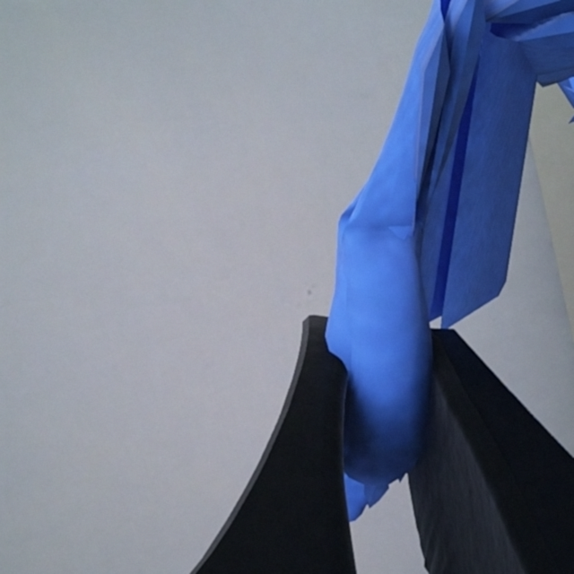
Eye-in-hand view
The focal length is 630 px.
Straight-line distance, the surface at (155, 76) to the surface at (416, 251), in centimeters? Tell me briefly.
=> Straight line: 39.0 centimeters.
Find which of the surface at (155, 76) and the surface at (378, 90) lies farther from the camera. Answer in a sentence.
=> The surface at (378, 90) is deeper.
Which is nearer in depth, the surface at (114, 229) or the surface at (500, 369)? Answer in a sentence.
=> The surface at (114, 229) is nearer the lens.
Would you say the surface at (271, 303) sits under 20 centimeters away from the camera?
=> No
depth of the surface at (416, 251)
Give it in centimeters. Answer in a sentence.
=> That's 8.7 centimeters.
